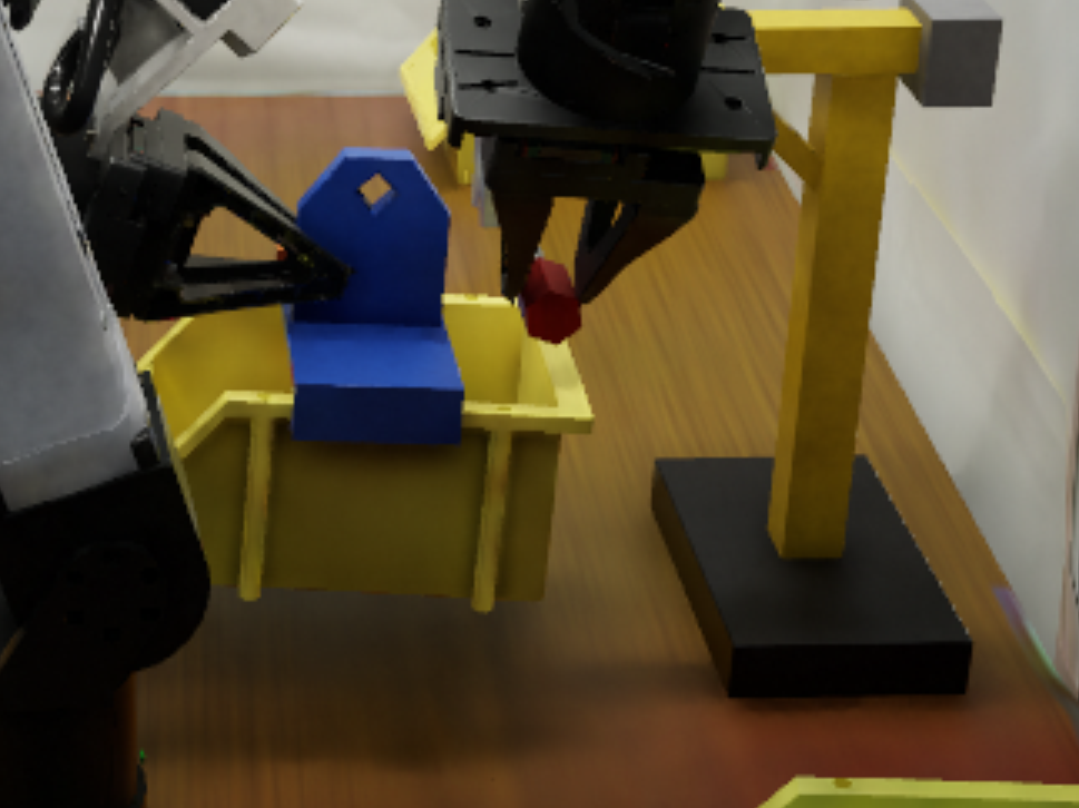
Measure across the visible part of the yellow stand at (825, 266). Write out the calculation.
Actual span ≈ 25.4 cm
Endpoints: (807, 697), (837, 10)
Apparent span = √((837 - 807)² + (697 - 10)²) = 688 px
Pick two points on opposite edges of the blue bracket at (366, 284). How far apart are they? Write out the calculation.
Actual span ≈ 10.9 cm
Endpoints: (356, 147), (379, 444)
Apparent span = √((379 - 356)² + (444 - 147)²) = 298 px
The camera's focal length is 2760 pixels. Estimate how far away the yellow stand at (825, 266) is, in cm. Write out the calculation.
Distance from the camera = focal length · actual span / apparent span = 2760 · 25.4 / 688 = 101.9 cm
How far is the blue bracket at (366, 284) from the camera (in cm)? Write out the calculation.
Distance from the camera = focal length · actual span / apparent span = 2760 · 10.9 / 298 = 101.0 cm
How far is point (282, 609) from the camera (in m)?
1.092
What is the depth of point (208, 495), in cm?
100.2
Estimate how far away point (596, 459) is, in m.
1.208
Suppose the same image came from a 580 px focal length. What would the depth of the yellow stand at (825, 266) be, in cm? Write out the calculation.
Distance from the camera = focal length · actual span / apparent span = 580 · 25.4 / 688 = 21.4 cm
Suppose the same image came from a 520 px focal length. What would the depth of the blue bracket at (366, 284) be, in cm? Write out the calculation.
Distance from the camera = focal length · actual span / apparent span = 520 · 10.9 / 298 = 19.0 cm
